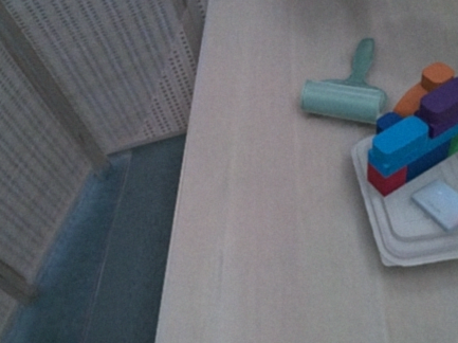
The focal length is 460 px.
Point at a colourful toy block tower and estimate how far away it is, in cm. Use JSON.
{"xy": [421, 134], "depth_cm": 49.3}
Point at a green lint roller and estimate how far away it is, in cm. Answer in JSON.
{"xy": [337, 101], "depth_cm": 66.8}
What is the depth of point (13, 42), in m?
1.29
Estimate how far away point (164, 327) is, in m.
0.56
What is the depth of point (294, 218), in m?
0.61
